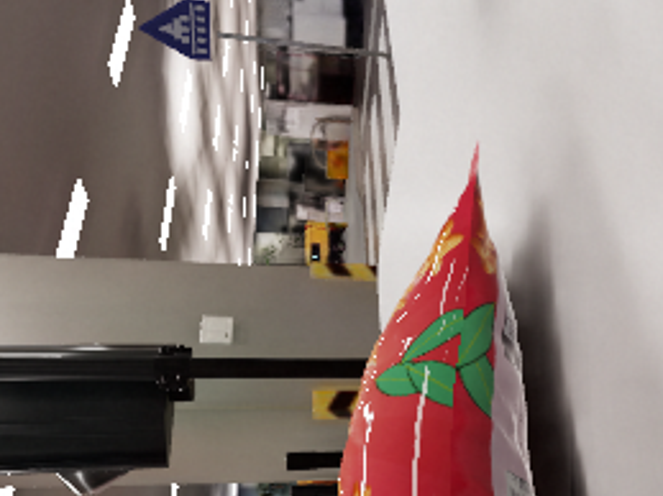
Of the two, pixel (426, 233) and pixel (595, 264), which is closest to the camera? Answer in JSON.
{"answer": "pixel (595, 264)"}
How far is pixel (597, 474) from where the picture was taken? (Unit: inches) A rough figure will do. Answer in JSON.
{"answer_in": 6}
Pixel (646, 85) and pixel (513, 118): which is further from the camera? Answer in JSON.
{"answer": "pixel (513, 118)"}
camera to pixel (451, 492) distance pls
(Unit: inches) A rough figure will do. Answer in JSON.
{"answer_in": 6}
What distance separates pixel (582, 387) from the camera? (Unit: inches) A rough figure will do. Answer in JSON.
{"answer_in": 7}
